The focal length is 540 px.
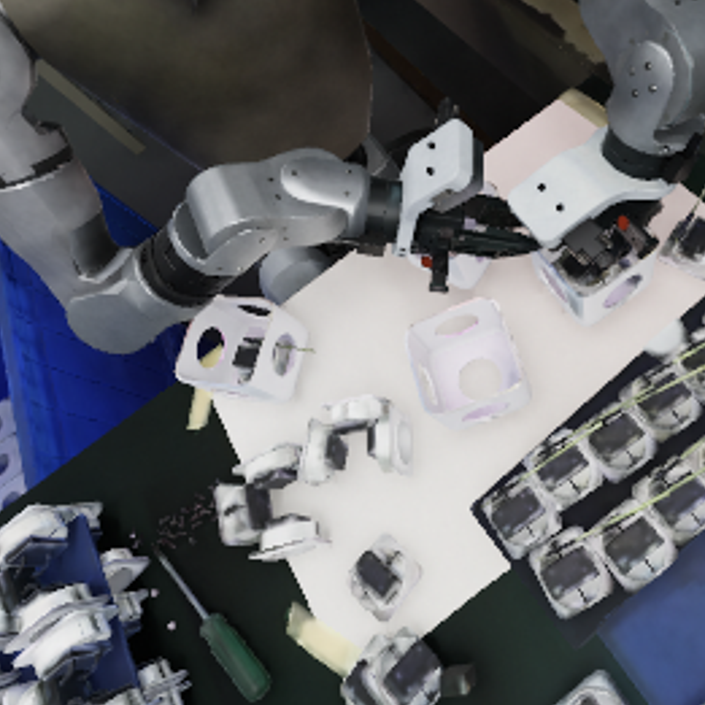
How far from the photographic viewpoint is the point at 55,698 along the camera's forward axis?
1.472 ft

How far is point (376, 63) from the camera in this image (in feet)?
5.523

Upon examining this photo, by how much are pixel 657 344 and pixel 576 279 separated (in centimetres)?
8.9

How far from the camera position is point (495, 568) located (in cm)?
42.3

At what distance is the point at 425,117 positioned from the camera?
1534 millimetres

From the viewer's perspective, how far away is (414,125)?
1541mm

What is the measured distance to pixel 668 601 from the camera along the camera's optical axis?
361mm

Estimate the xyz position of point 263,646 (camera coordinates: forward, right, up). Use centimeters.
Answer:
(49.0, -5.3, -23.1)

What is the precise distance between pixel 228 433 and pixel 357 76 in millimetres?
354

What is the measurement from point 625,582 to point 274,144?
447 millimetres

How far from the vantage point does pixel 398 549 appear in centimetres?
45.5

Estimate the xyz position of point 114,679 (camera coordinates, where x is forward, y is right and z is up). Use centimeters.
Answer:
(47.9, -15.7, -23.5)

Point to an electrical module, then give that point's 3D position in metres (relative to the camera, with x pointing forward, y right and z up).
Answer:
[568,576], at (0.371, 0.163, -0.155)

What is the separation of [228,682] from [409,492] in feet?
0.668

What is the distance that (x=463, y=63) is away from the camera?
1539mm
